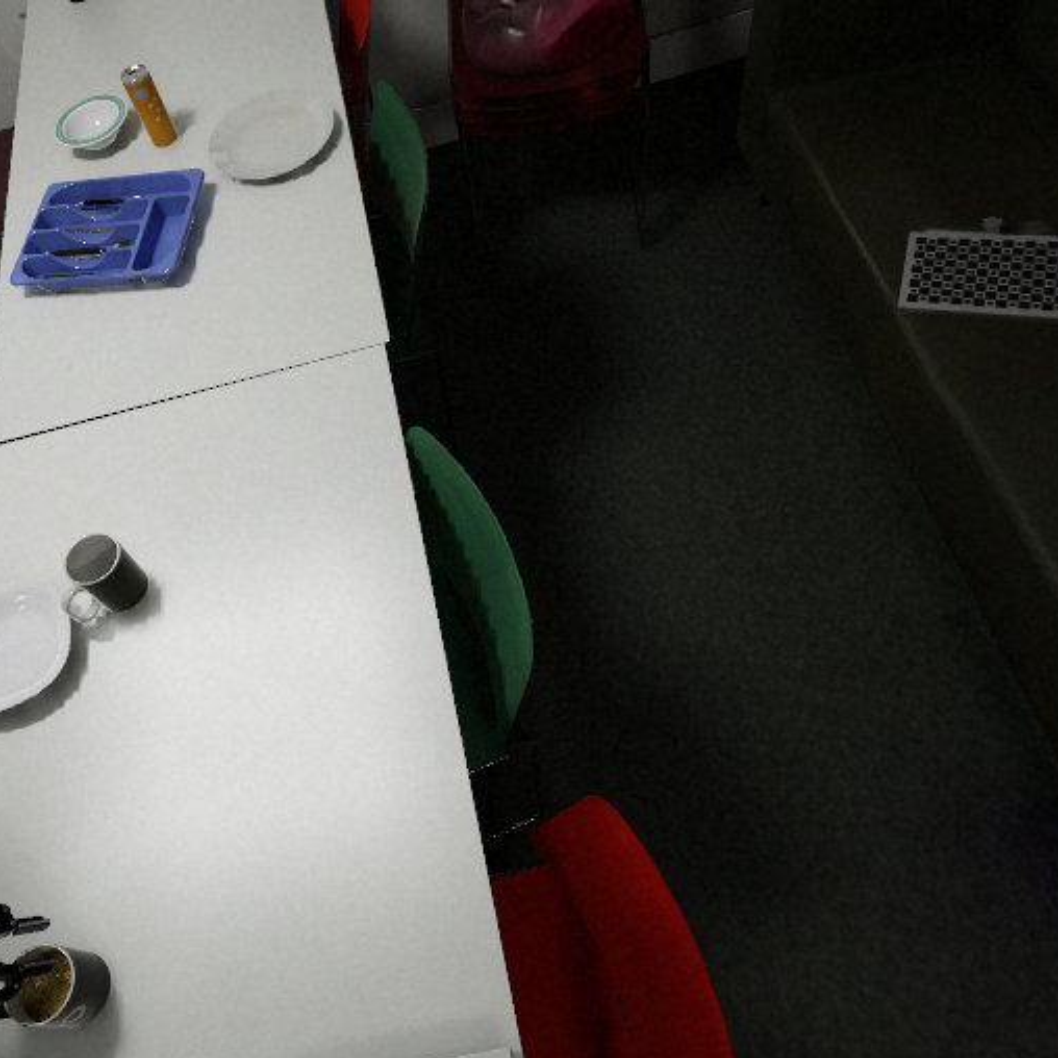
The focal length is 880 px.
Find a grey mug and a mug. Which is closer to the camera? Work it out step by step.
Grey mug: pixel (111, 580), depth: about 127.1 cm
Mug: pixel (84, 990), depth: about 103.5 cm
Comparison: 103.5 < 127.1
Answer: mug
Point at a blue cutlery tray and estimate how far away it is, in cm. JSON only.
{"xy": [153, 246], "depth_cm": 170.5}
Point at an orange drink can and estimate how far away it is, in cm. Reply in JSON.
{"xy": [144, 88], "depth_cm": 175.2}
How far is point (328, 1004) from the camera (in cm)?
103.7
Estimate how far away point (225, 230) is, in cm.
170.6
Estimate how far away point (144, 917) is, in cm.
112.6
